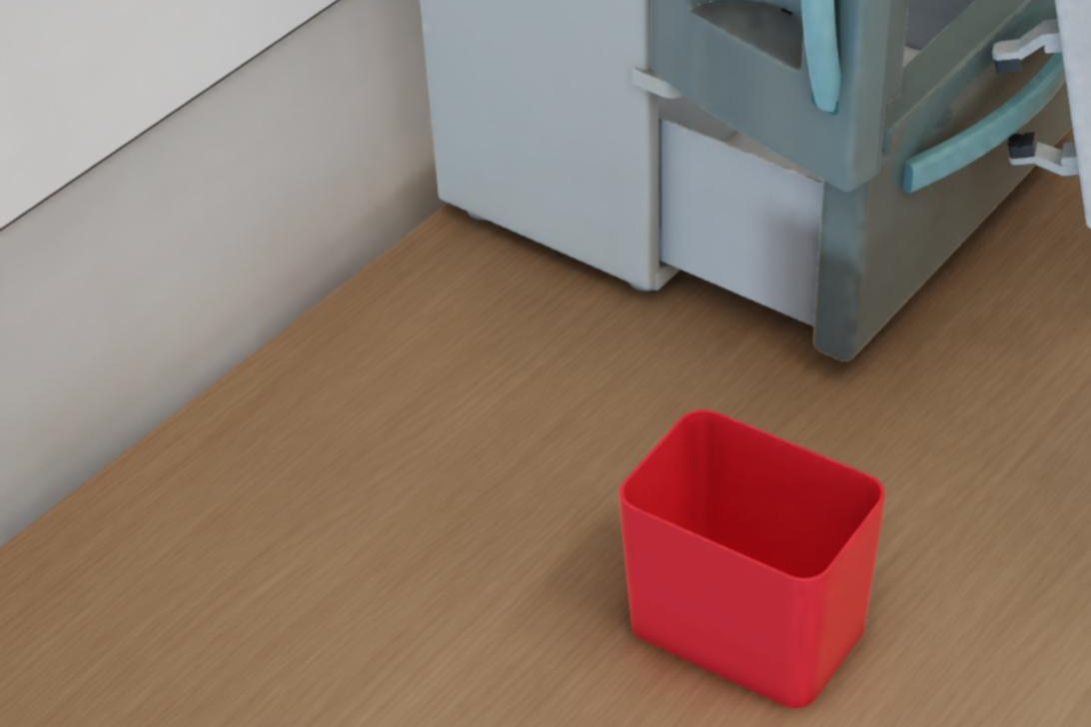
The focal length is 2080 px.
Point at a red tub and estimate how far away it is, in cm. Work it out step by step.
Position in the image: (775, 616)
Endpoints: (698, 664), (790, 442)
Apparent size = √((790 − 698)² + (664 − 442)²) = 240 px
Real size ≈ 14.5 cm
Depth = focal length × real size ÷ apparent size = 2080 × 14.5 ÷ 240 = 125.7 cm
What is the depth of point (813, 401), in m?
1.420
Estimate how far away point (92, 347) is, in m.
1.389
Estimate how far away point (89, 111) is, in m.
1.291
